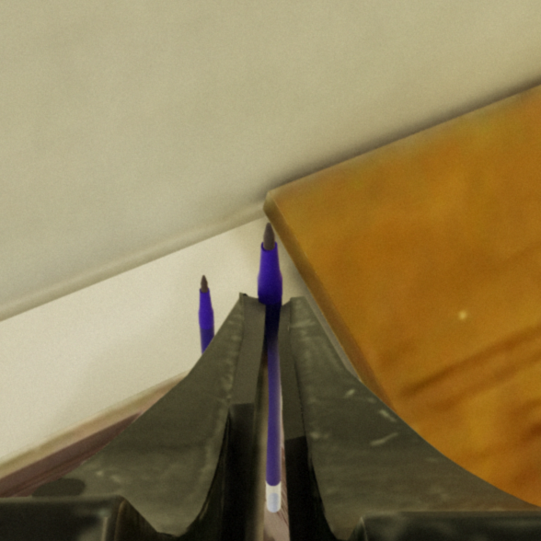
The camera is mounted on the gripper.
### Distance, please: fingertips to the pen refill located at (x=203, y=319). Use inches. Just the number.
3.2

